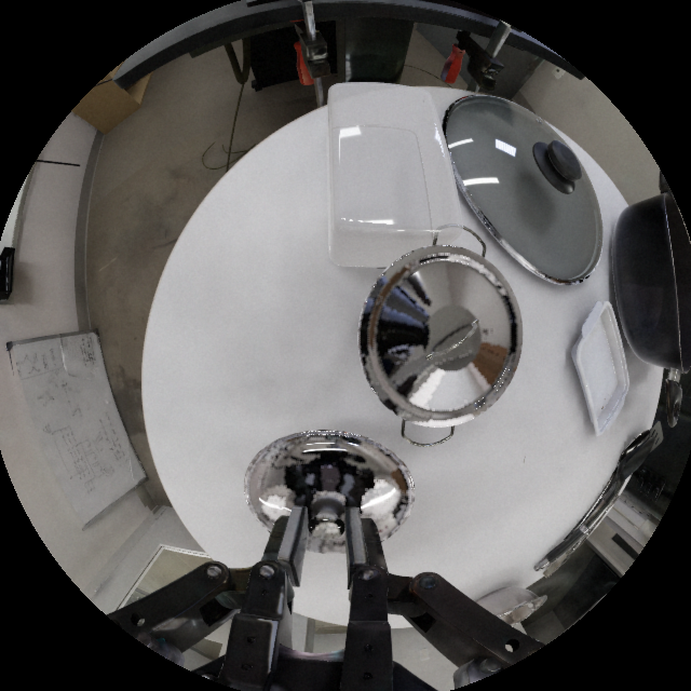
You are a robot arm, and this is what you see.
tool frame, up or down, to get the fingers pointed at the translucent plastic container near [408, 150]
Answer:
For pointing at the translucent plastic container near [408, 150], the required vertical shift in the gripper's frame is up.
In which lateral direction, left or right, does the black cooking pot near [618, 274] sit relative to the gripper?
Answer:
Right, I think.
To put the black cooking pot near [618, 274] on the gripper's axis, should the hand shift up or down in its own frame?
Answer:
In the end effector's frame, pointing straight at the black cooking pot near [618, 274] requires the gripper to move up.
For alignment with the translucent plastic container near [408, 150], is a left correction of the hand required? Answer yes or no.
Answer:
No.
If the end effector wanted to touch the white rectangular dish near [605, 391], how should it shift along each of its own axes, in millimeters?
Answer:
In the end effector's own frame, reaching the white rectangular dish near [605, 391] takes a move of 358 millimeters to the right, 16 millimeters up and 98 millimeters forward.
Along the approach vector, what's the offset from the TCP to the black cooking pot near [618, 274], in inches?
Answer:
The black cooking pot near [618, 274] is 3.1 inches ahead.
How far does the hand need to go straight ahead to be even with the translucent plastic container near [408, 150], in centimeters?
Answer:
3.0 centimeters from the fingertips.
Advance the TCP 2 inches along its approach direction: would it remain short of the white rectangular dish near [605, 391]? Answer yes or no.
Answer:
Yes.
